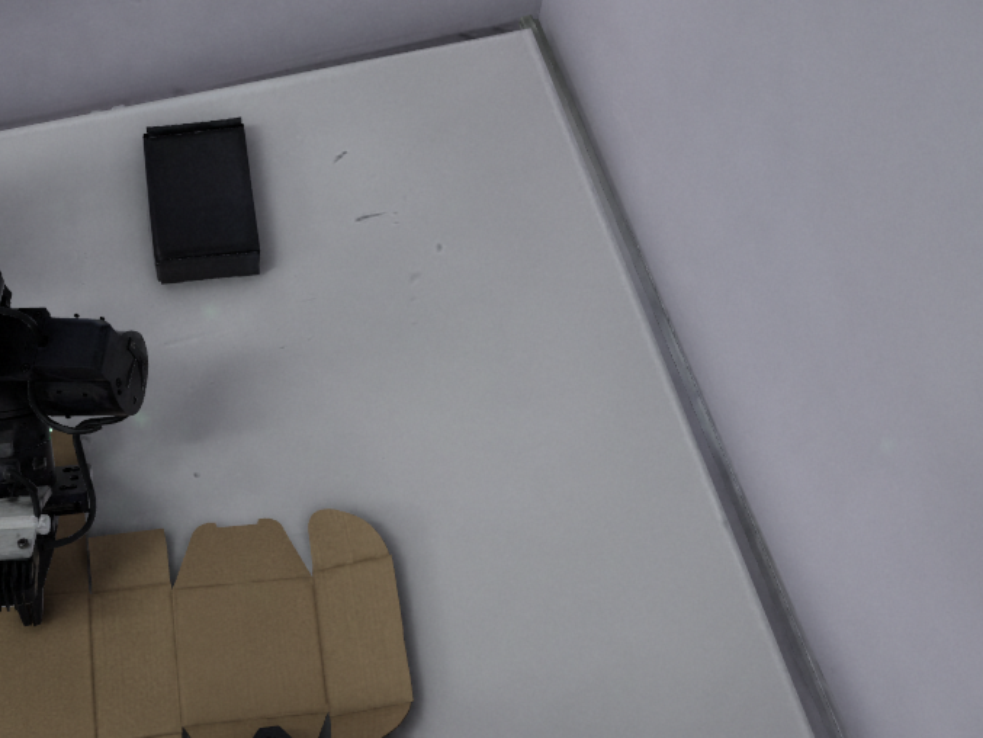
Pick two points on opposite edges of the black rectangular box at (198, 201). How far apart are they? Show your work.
Physical size ≈ 8.4 cm
Opposite edges: (146, 207), (252, 195)
Size in pixels = √((252 − 146)² + (207 − 195)²) = 107 px
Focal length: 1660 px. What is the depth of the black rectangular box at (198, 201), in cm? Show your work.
Distance from the camera = focal length × physical size ÷ size in pixels = 1660 × 8.4 ÷ 107 = 130.3 cm
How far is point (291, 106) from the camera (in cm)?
138.3
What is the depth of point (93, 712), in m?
1.13
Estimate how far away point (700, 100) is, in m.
1.16
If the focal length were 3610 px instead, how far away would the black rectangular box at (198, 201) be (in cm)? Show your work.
Distance from the camera = focal length × physical size ÷ size in pixels = 3610 × 8.4 ÷ 107 = 283.4 cm
